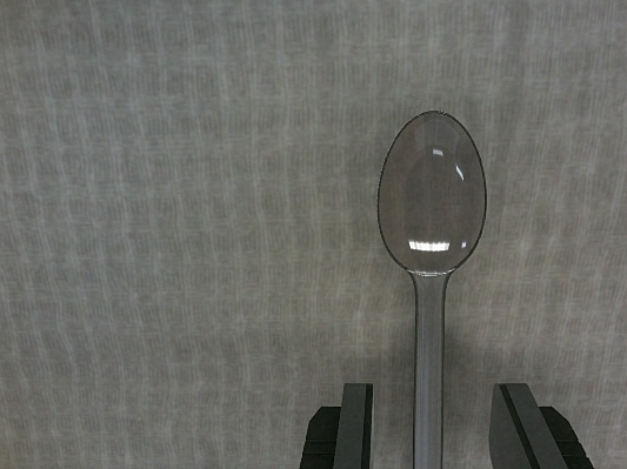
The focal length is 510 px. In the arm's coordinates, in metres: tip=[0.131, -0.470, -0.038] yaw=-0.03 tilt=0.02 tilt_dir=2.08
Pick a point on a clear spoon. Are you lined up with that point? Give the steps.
Clear spoon: pixel (418, 175)
Going straight down, the gripper lands at: (422, 342)
Gap right in the image ≈ -0.002 m
Gap up in the image ≈ 0.050 m
Image right, in the arm's axes = (cos(yaw), sin(yaw)) = (cos(-0.03), sin(-0.03)) = (1.000, -0.030)
Image up, in the arm's axes = (-sin(yaw), cos(yaw)) = (0.030, 1.000)
Move = gap right × image right + gap up × image up = -0.002 × (1.000, -0.030) + 0.050 × (0.030, 1.000) = (-0.001, 0.050) m
Target = tip + move = (0.131, -0.470) + (-0.001, 0.050) = (0.130, -0.420) m
Distance to move = √((-0.001)² + 0.050²) = 0.050 m
Lined up (within 0.02 m)? 0.050 ≥ 0.02, so no
